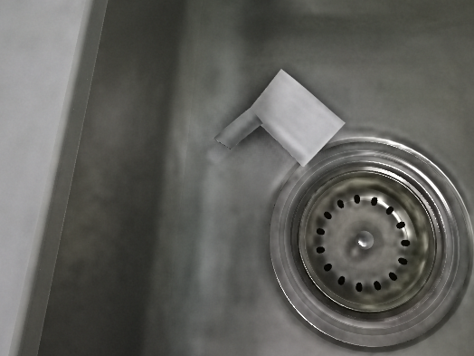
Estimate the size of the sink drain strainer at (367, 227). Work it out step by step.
Actual span: about 8.0 cm
Endpoints: (367, 170), (367, 313)
Apparent span = 313 - 170 = 143 px
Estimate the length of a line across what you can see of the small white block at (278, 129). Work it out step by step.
Actual span: about 4.6 cm
Endpoints: (252, 104), (310, 160)
Apparent span = sqrt((310 - 252)^2 + (160 - 104)^2) = 81 px
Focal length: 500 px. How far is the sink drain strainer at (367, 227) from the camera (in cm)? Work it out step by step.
Distance = focal length * actual span / apparent span = 500 * 8.0 / 143 = 28.0 cm
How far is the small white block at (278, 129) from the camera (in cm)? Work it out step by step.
Distance = focal length * actual span / apparent span = 500 * 4.6 / 81 = 28.4 cm
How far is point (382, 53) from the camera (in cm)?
31.8
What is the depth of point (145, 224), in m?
0.235
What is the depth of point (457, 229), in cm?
27.9
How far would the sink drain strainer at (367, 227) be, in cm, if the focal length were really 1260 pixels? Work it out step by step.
Distance = focal length * actual span / apparent span = 1260 * 8.0 / 143 = 70.5 cm
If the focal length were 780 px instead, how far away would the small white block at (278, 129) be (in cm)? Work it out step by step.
Distance = focal length * actual span / apparent span = 780 * 4.6 / 81 = 44.3 cm
